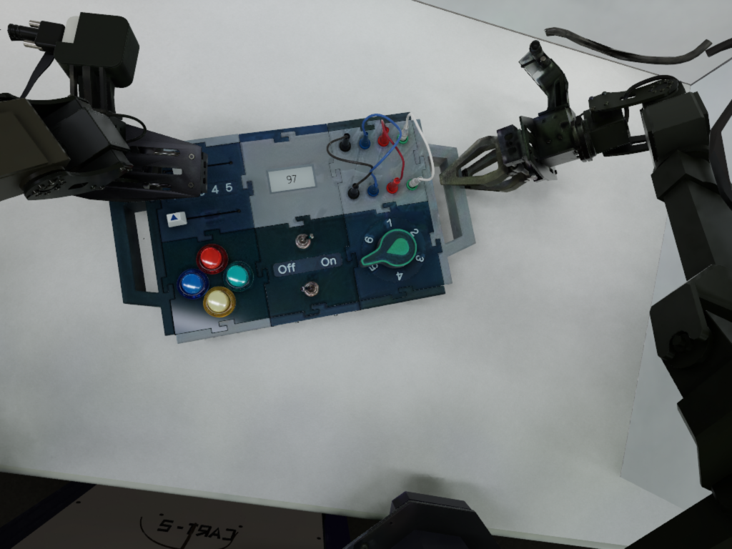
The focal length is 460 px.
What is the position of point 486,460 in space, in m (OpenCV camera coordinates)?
(0.155, 0.239, 0.590)

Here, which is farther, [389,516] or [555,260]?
[555,260]

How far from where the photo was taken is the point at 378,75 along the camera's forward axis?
62.9 cm

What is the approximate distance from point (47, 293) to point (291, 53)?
17.03 inches

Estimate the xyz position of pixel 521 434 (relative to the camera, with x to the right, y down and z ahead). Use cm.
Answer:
(20.3, 20.9, 59.9)

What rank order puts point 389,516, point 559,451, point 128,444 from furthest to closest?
point 559,451 > point 128,444 > point 389,516

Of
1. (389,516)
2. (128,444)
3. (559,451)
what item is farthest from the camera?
(559,451)

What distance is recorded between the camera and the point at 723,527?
204mm

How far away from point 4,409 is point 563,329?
69.9 centimetres

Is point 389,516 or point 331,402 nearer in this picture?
point 389,516

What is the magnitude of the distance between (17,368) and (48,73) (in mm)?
367

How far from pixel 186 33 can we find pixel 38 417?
20.11 inches

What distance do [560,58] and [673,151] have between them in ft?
1.222

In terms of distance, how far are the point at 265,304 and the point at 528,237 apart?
0.366m

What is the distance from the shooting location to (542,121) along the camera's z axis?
1.588 feet

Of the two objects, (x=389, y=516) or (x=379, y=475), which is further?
(x=379, y=475)

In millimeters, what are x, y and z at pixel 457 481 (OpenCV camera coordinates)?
(117, 264, 583)

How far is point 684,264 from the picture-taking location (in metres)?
0.297

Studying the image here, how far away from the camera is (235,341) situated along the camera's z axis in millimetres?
570

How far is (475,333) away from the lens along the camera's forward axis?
1.988 feet

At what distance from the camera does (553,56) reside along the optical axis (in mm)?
662

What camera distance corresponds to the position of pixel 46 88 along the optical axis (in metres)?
0.576

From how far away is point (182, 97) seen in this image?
1.951ft
